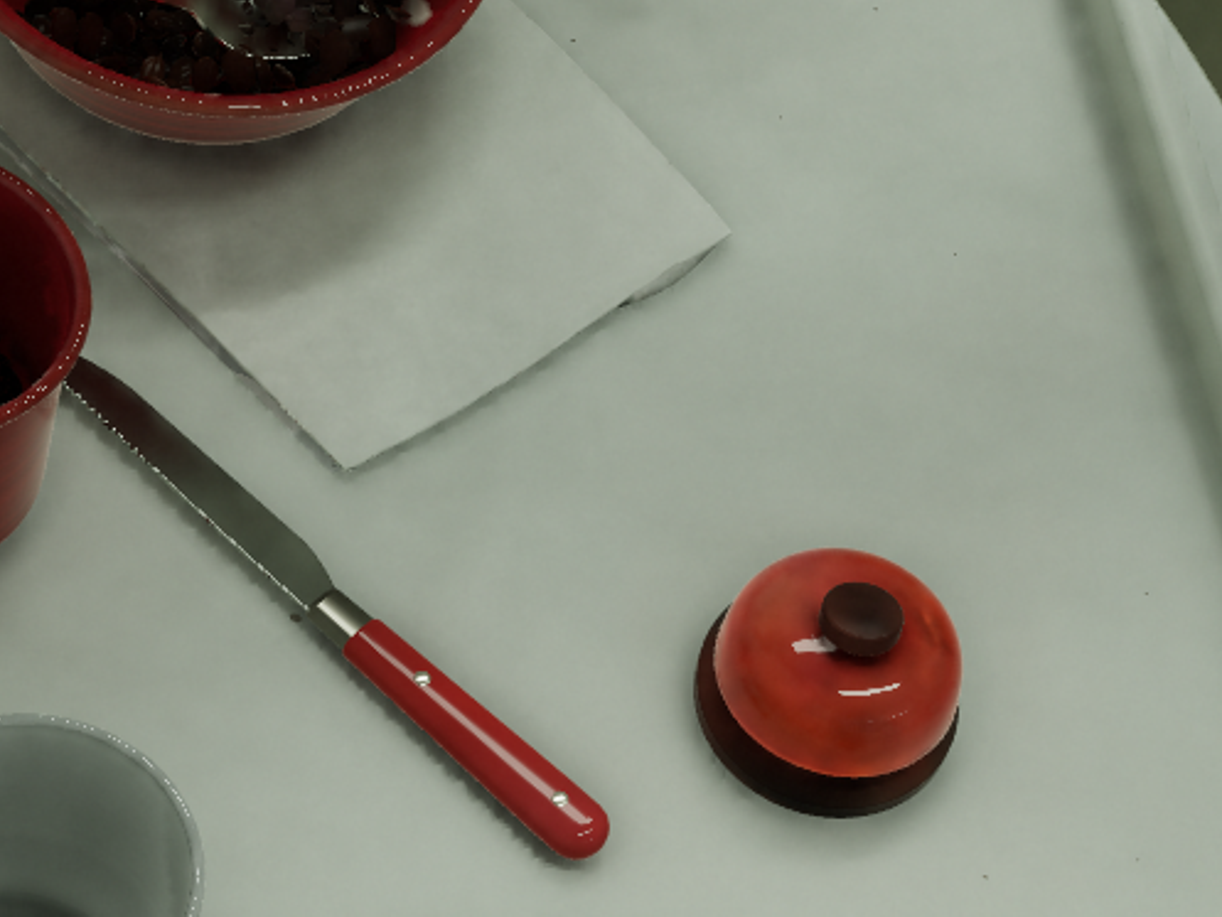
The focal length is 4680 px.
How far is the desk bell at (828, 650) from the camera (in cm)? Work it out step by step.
Physical span ≈ 7.1 cm
Opposite edges: (828, 548), (828, 818)
Span in the image = 818 − 548 = 270 px
Distance from the camera = focal length × physical span / span in the image = 4680 × 7.1 / 270 = 123.1 cm
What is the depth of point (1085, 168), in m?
1.375
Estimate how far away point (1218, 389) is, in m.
1.320
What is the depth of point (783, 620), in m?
1.224
